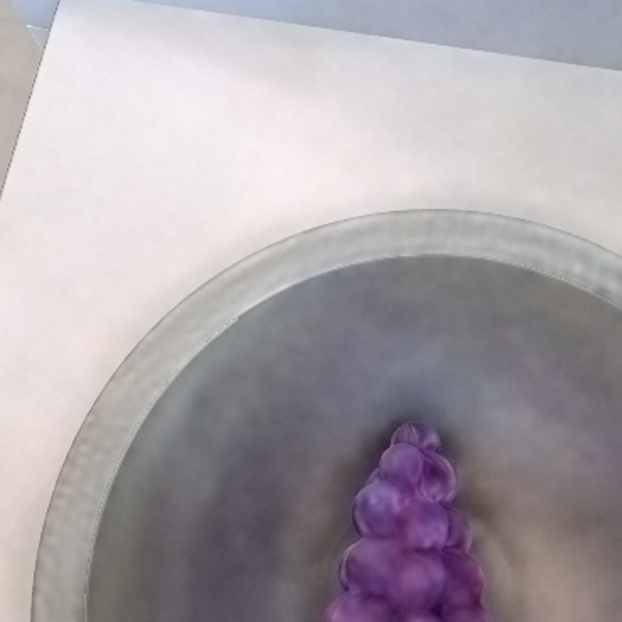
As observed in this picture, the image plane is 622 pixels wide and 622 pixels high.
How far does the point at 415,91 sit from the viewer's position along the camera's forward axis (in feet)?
0.76

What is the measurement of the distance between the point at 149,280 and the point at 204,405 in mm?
32

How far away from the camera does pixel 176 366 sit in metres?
0.22

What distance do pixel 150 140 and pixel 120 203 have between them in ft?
0.05

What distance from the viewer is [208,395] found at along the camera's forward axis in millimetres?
232

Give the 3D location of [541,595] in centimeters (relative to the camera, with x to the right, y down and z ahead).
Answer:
(5.8, 7.1, 25.1)

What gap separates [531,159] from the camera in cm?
22.6

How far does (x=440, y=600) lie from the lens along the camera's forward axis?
22.5 centimetres

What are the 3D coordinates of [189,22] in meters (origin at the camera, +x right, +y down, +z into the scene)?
(-0.029, -0.068, 0.241)

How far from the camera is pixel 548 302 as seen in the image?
0.23 m

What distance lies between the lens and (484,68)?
233 millimetres

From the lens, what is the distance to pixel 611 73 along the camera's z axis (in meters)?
0.23
